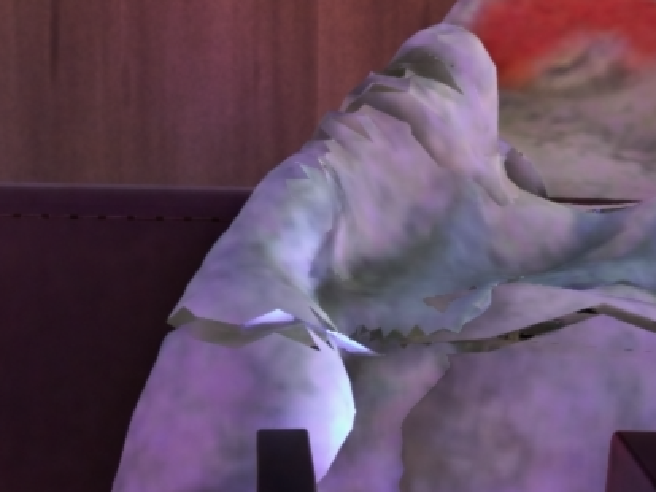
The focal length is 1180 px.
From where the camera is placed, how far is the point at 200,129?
916 millimetres

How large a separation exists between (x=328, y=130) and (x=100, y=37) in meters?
0.73

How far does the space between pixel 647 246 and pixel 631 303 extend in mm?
27

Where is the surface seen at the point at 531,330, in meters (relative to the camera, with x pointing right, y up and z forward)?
(0.039, -0.016, 0.228)

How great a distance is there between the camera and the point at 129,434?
0.19 m

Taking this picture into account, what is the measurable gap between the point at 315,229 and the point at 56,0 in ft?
2.48

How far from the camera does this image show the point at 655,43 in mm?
264

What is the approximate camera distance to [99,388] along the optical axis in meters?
0.23

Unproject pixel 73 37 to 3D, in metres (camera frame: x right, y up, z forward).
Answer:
(-0.195, 0.160, 0.908)

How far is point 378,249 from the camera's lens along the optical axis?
0.22 m

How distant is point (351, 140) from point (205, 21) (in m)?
0.72

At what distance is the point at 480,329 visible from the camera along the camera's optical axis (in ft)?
0.66

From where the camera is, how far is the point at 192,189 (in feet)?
0.79

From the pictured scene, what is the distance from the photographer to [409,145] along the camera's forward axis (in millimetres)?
220

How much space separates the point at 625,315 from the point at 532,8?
0.279 feet

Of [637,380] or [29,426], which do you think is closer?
[637,380]

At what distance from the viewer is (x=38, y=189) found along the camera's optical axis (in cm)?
23.7

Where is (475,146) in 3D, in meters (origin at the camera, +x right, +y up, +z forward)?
(0.028, 0.019, 0.228)

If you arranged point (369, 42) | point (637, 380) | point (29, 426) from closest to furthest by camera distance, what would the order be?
1. point (637, 380)
2. point (29, 426)
3. point (369, 42)

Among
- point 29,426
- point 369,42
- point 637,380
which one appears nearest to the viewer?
point 637,380

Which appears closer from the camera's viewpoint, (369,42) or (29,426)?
(29,426)
